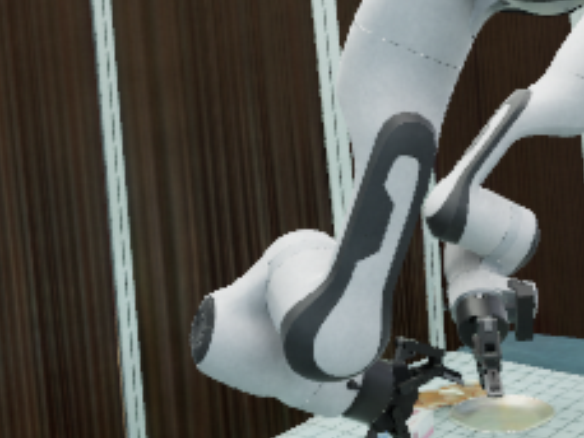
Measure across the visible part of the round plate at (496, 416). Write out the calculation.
Physical span ≈ 13.2 cm
Opposite edges: (449, 415), (555, 415)
Apparent span = 555 − 449 = 106 px
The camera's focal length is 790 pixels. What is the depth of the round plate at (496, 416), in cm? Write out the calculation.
Distance from the camera = focal length × physical span / apparent span = 790 × 13.2 / 106 = 98.4 cm
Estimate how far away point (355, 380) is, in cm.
83.3
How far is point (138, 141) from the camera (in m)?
1.244
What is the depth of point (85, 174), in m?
1.161
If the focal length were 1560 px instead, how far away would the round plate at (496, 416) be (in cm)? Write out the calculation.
Distance from the camera = focal length × physical span / apparent span = 1560 × 13.2 / 106 = 194.3 cm
